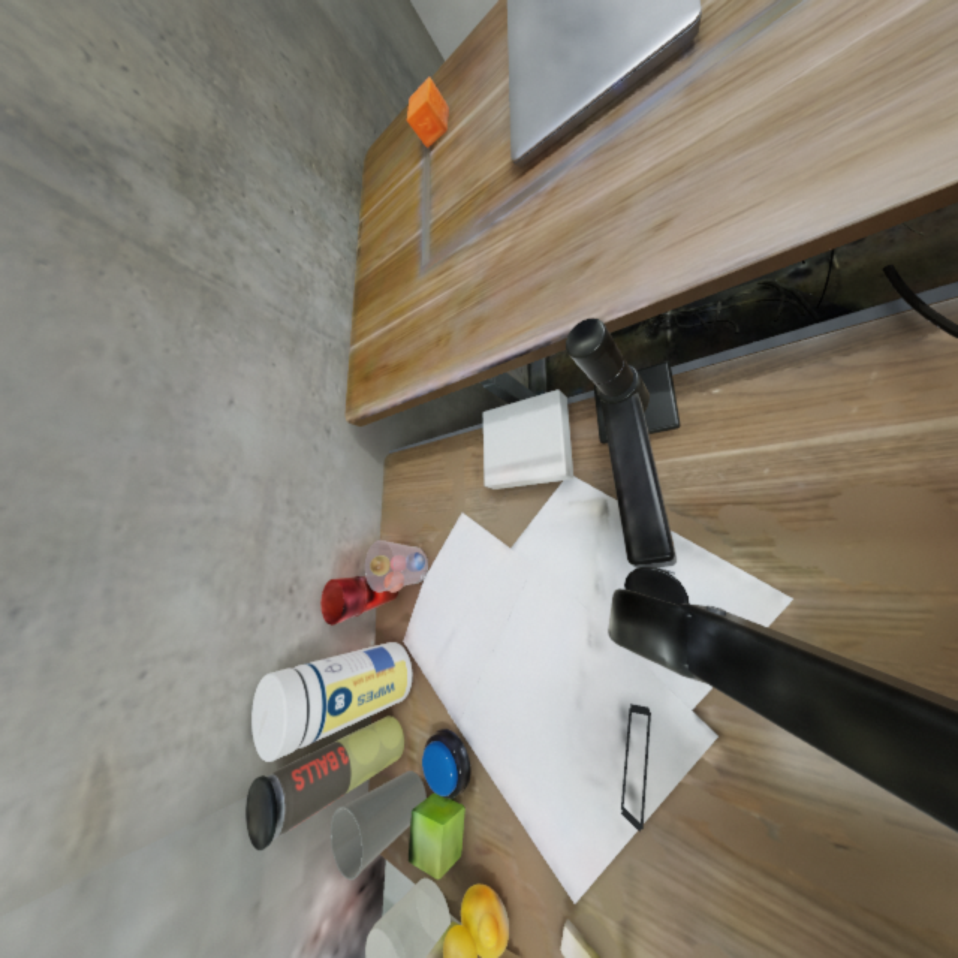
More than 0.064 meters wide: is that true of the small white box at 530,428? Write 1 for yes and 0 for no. 1
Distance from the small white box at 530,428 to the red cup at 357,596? ~0.412 meters
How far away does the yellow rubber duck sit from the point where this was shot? ~0.406 meters
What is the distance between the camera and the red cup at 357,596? ~0.579 meters
